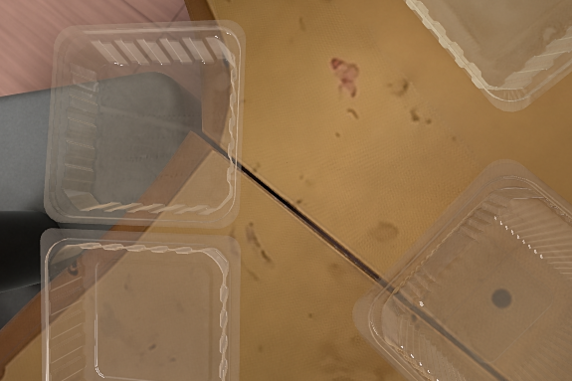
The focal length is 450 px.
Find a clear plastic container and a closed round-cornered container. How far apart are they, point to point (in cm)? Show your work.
Clear plastic container: at (165, 343), depth ≈ 24.7 cm
Closed round-cornered container: at (476, 286), depth ≈ 17.5 cm
Difference across the image ≈ 14.3 cm
Depth difference = 24.7 - 17.5 = 7.2 cm
Total distance = √(difference across the image² + depth difference²) = √(14.3² + 7.2²) = 16.0 cm
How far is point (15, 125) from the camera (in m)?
0.82
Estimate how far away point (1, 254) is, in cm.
64.3
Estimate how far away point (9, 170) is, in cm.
81.9
